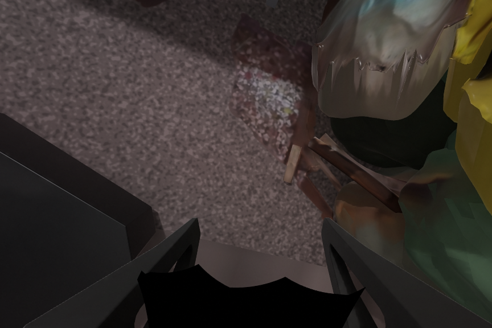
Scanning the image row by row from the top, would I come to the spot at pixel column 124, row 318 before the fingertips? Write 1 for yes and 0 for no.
0
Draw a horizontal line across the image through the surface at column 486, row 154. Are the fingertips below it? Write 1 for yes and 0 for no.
1
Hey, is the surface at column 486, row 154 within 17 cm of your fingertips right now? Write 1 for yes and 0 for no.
0
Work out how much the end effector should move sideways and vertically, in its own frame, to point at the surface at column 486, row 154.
26.5 cm right, 1.5 cm down
